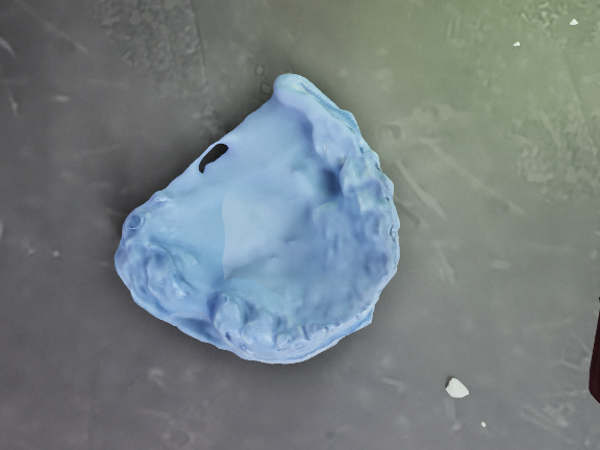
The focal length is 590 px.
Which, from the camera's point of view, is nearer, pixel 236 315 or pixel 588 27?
pixel 236 315

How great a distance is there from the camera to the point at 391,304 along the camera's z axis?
0.537 ft

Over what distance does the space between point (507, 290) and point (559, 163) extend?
0.129 feet

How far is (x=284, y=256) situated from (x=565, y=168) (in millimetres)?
83

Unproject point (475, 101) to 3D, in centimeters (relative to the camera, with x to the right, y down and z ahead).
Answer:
(5.0, -3.5, 17.3)

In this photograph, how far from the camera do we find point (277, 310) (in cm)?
14.1

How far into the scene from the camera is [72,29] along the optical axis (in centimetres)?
17.6

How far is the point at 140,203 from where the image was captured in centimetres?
16.8

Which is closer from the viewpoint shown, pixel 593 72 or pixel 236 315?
pixel 236 315

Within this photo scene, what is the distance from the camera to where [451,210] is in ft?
0.551

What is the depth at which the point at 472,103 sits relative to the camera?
0.567ft

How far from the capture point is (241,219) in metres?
0.155

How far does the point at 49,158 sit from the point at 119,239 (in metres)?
0.032

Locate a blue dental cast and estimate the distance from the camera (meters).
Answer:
(281, 217), 0.159 meters

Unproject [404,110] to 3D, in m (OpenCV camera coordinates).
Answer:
(0.030, -0.033, 0.172)

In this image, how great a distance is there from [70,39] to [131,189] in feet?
0.165

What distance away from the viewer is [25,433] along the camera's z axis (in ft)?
0.517
